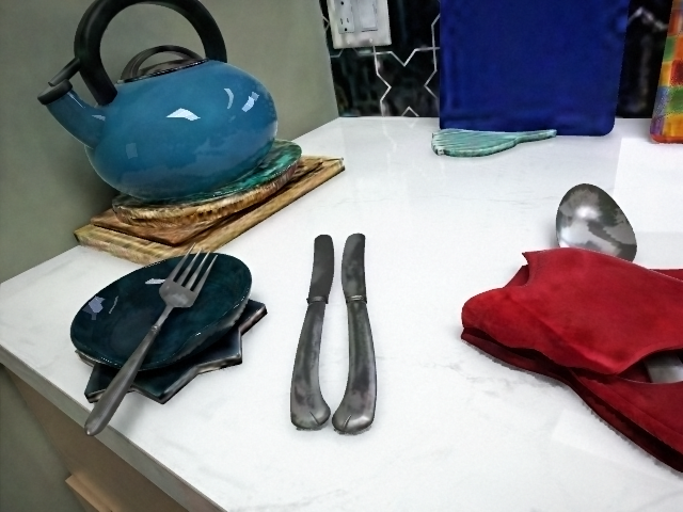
Q: between the table knife located at [356, 412] and the round kettle stand located at [155, 212] which is further from camera
Options: the table knife | the round kettle stand
A: the round kettle stand
Q: distance camera point [169, 284]
Options: 36.9 cm | 71.7 cm
A: 36.9 cm
Q: Hey, which is nearer the camera, point [130, 429] or point [450, 243]?
Options: point [130, 429] | point [450, 243]
A: point [130, 429]
Q: What's the depth to the blue kettle located at [154, 157]?
Options: 45.0 cm | 24.2 cm
A: 45.0 cm
Q: does point [284, 57] sit further than 100 cm away from the lens
Options: Yes | No
A: No
Q: Taking 40 cm as the threshold, is point [137, 22] beyond it from the camera?
Options: No | Yes
A: Yes
